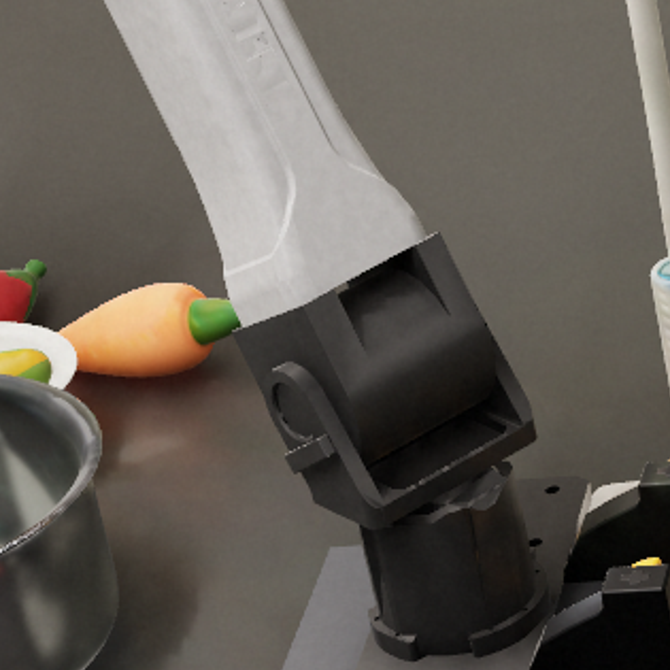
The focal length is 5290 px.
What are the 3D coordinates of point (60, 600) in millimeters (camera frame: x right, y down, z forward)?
(-109, 106, 2106)

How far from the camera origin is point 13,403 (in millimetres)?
2191

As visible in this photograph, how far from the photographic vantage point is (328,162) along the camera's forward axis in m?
1.971

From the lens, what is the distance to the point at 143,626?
2.160 meters

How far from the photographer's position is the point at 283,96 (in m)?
1.967

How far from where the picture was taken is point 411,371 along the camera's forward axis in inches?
77.55

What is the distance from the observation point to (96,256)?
8.117 ft

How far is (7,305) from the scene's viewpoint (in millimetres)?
2397

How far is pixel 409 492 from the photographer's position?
197.2 cm

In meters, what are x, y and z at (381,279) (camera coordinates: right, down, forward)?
(0.018, -0.021, 1.992)

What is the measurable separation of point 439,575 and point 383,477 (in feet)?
0.140
